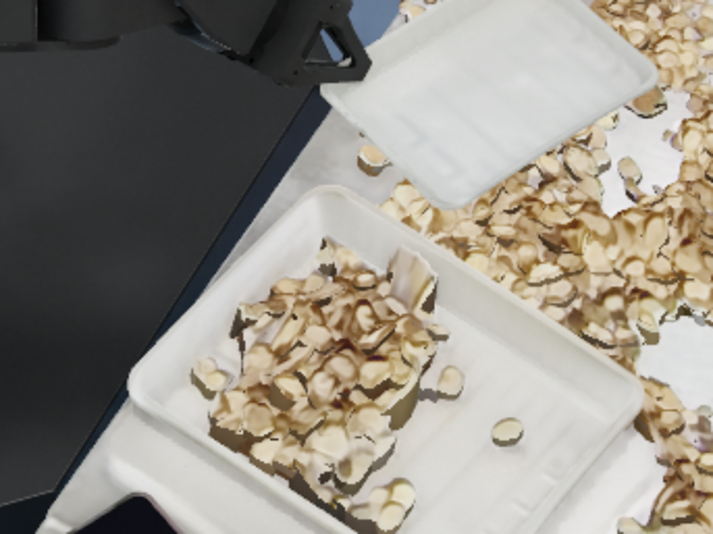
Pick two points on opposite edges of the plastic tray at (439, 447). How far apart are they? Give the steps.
Physical size ~ 26.3 cm
Edges: (218, 280), (561, 503)
Apparent size = sqrt((561 - 218)**2 + (503 - 280)**2) = 409 px
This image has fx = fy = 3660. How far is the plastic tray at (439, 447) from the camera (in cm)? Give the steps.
Distance = focal length * physical size / apparent size = 3660 * 26.3 / 409 = 235.3 cm
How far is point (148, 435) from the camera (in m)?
2.23
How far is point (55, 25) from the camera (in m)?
2.15
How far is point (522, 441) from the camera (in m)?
2.24
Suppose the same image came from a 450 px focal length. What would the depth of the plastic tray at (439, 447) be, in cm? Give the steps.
Distance = focal length * physical size / apparent size = 450 * 26.3 / 409 = 28.9 cm
